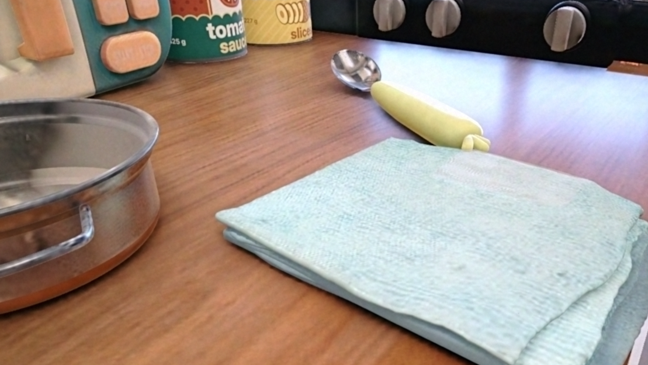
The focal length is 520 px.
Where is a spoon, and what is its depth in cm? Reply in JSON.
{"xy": [426, 113], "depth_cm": 23.3}
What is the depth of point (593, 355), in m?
0.119
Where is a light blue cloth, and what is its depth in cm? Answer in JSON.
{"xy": [432, 268], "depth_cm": 14.1}
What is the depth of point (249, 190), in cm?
19.9
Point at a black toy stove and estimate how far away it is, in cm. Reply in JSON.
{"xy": [525, 6], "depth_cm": 36.9}
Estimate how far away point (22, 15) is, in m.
0.246
